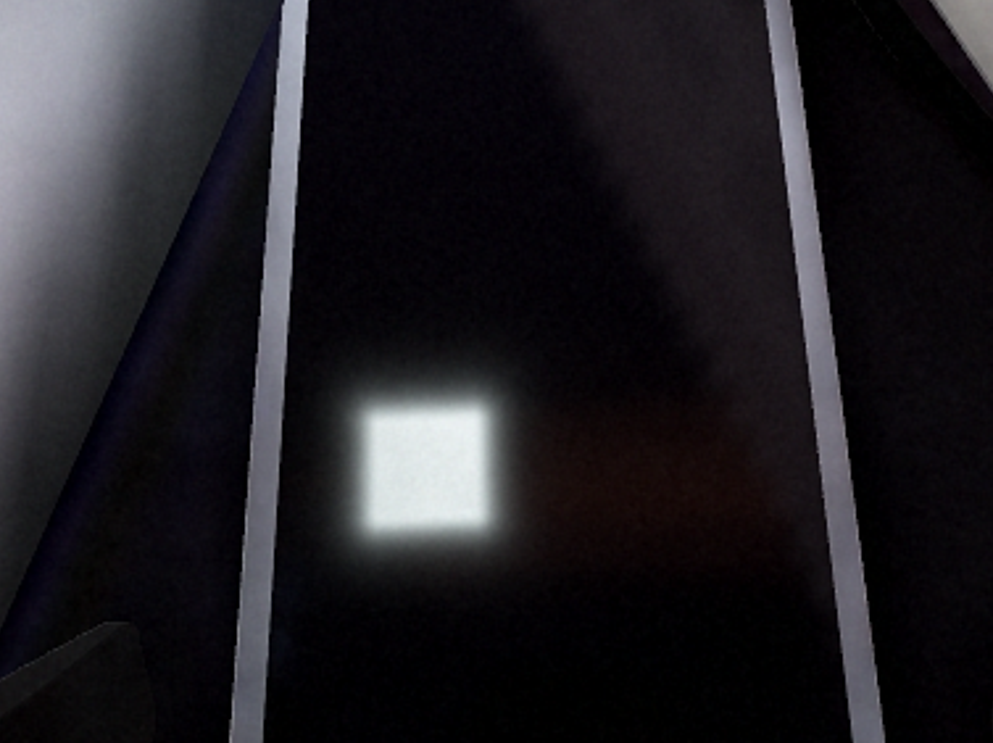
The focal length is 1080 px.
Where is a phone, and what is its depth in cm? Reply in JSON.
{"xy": [496, 486], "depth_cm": 13.8}
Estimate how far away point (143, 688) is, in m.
0.112
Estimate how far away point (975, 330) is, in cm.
15.8
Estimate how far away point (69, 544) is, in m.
0.144
